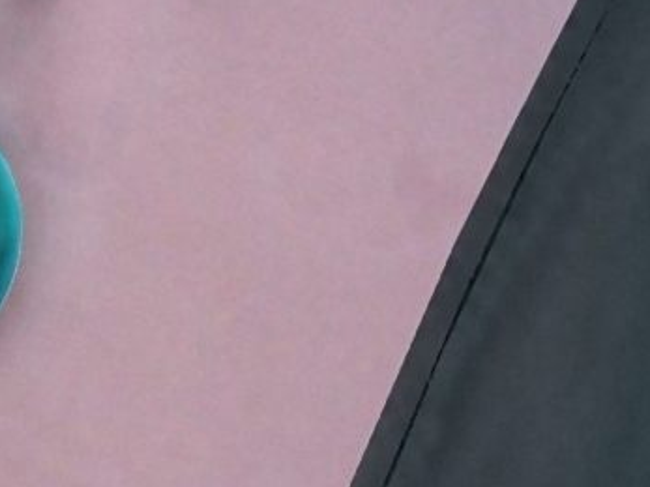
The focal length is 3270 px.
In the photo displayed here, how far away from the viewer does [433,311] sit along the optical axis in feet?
0.56

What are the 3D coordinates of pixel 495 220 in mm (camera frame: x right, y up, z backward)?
(9, 1, -166)

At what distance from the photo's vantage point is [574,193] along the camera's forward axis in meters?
0.16

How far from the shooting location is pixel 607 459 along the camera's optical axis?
0.492 feet

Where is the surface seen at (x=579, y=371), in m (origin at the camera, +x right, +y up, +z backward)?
(0.012, -0.006, -0.153)

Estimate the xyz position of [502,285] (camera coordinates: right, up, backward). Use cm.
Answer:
(0.9, -0.2, -16.1)

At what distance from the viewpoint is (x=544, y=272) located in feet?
0.52

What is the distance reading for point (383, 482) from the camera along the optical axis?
0.17 m

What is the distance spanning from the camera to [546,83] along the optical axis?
16.7 centimetres

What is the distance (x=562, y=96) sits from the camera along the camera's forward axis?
0.535ft

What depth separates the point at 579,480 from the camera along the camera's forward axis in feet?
0.50

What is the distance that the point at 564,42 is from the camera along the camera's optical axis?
166 mm
